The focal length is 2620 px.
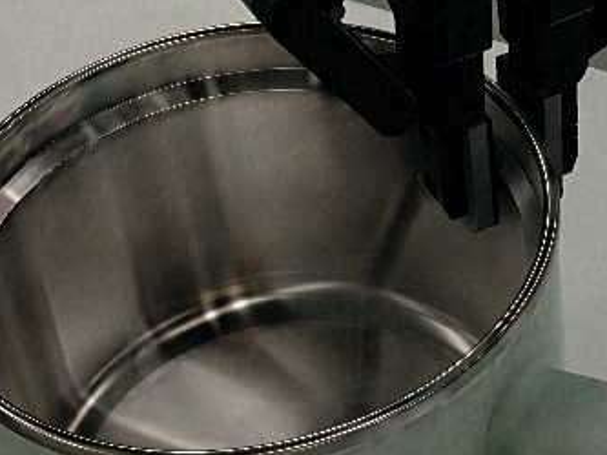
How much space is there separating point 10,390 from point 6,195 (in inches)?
2.04

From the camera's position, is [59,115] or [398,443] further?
[59,115]

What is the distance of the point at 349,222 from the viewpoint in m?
0.737

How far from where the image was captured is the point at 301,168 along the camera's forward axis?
0.727 m

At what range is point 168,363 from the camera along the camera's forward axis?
746 mm

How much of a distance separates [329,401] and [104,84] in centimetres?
10.8

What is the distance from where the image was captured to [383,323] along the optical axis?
2.448 ft

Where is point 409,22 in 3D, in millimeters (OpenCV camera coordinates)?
(26, -50, 640)

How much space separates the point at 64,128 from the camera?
70.1 cm

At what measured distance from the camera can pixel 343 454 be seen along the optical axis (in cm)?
59.5

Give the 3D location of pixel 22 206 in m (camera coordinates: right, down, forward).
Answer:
(-0.074, -0.006, 0.691)

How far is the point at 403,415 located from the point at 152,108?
15.1cm

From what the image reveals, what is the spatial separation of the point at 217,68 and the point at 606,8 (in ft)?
0.379

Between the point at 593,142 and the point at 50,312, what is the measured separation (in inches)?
10.44

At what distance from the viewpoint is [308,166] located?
2.382 feet

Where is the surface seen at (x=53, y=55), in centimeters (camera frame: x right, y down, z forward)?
(-9.4, -6.5, 99.1)

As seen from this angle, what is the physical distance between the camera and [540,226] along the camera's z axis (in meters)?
0.652

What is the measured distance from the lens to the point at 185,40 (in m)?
0.703

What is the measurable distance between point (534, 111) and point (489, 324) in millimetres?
87
